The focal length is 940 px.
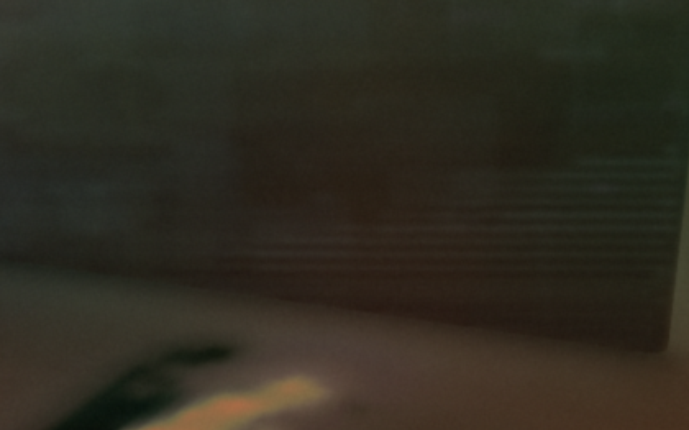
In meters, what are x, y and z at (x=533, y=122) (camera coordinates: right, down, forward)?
(0.045, -0.022, 0.222)

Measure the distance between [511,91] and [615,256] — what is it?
1.85 inches

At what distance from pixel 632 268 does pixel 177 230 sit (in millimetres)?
122

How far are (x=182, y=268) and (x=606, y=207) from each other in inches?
4.64

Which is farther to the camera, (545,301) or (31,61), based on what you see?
(31,61)

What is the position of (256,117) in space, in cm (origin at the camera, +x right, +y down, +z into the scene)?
(-2.3, -2.6, 24.7)

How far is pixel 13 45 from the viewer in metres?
0.266

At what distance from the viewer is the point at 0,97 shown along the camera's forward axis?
0.894ft

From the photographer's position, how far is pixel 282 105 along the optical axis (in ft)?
0.798

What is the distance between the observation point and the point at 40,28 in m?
0.262

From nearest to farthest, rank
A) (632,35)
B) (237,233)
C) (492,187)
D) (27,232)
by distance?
(632,35) → (492,187) → (237,233) → (27,232)

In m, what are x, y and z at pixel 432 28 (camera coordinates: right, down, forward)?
(0.021, -0.045, 0.225)

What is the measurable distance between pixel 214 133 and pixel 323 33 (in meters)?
0.042

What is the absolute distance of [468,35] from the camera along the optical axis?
22.2 centimetres

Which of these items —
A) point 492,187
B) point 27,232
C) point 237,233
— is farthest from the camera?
point 27,232

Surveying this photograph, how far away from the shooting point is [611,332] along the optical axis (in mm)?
229

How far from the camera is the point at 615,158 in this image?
0.715ft

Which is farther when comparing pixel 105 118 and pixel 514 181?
pixel 105 118

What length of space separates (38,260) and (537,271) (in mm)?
148

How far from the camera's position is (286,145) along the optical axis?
246 millimetres

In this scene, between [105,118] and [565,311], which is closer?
[565,311]

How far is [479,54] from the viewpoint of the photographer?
222 millimetres

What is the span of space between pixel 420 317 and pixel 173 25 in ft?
0.329
